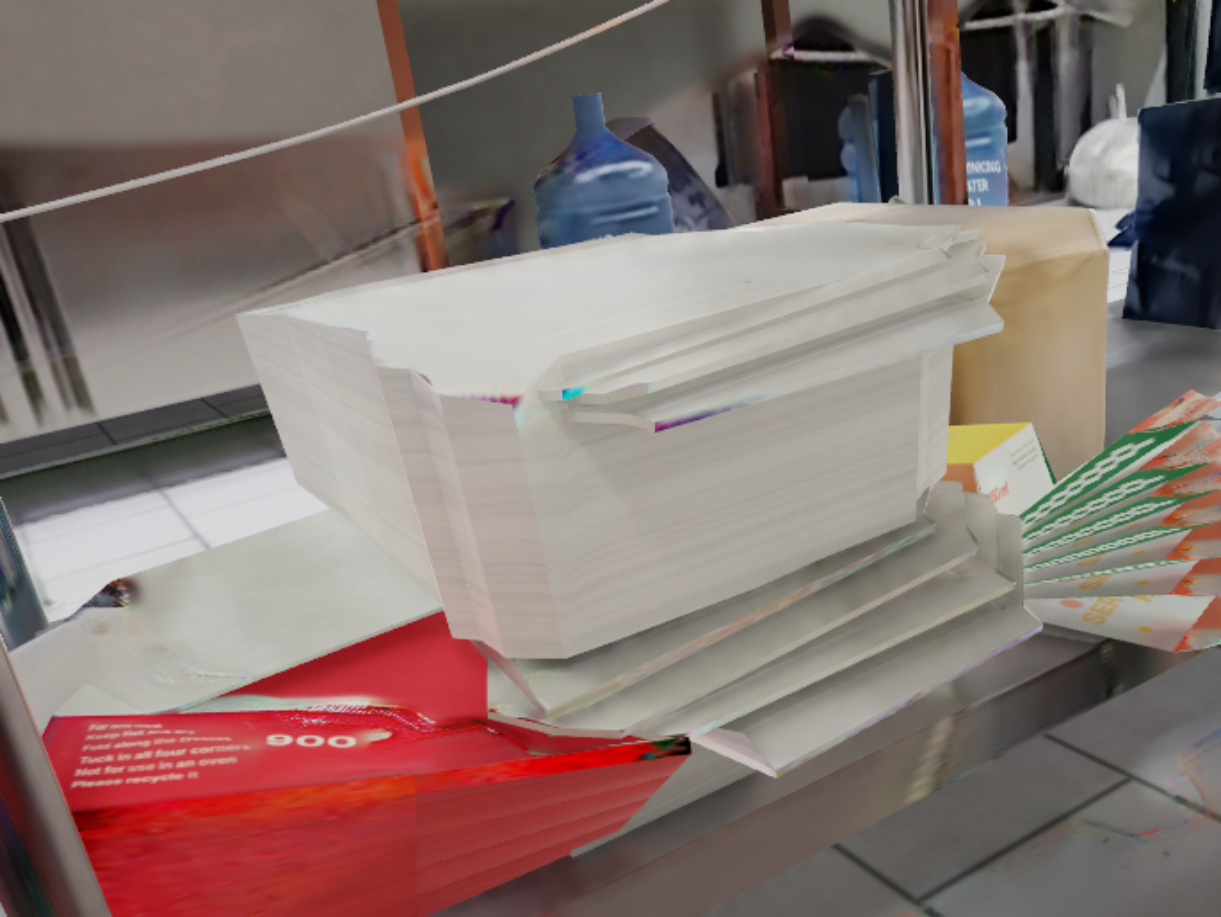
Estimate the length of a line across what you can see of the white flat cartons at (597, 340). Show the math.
True size ≈ 29.1 cm
Edge pixels: (345, 389), (1003, 263)
Apparent size = sqrt((1003 - 345)^2 + (389 - 263)^2) = 670 px
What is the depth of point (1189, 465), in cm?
63.5
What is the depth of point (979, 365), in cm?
84.4
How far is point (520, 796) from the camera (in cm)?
46.7
